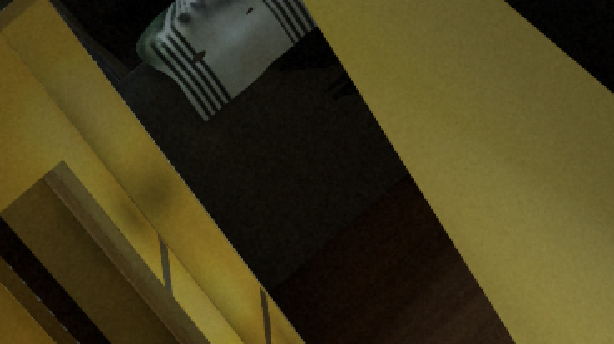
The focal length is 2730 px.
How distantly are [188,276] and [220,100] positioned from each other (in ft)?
4.80

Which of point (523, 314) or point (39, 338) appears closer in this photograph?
point (39, 338)

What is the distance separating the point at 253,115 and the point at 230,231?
23.8 centimetres

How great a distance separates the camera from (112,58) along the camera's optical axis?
15.783 ft

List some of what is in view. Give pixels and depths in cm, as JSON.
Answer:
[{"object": "striped cloth", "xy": [228, 50], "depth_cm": 441.0}]

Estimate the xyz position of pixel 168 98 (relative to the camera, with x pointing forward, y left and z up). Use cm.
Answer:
(441.1, 22.3, 11.8)

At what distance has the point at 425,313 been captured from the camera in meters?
4.88

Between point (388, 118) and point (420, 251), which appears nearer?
point (388, 118)

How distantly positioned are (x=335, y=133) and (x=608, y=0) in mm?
1550

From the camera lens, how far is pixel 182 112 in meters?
4.46

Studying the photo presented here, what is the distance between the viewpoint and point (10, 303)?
2.87 metres

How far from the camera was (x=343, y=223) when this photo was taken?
190.55 inches

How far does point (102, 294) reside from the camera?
15.335ft

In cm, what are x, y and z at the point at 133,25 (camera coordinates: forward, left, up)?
(486.4, 30.8, 26.1)

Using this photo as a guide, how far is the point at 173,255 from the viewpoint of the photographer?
298.2cm

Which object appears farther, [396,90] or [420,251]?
[420,251]

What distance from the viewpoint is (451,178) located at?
2.90 metres

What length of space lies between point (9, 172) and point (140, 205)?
19.3 centimetres
